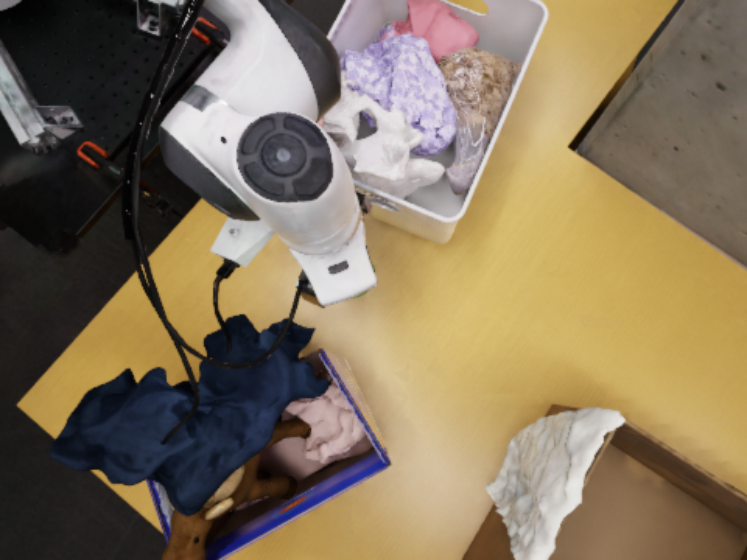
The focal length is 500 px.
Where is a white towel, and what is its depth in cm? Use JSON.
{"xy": [550, 476], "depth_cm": 55.6}
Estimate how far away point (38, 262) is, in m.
1.588
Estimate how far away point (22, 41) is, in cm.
80.4
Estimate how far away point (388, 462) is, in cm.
56.3
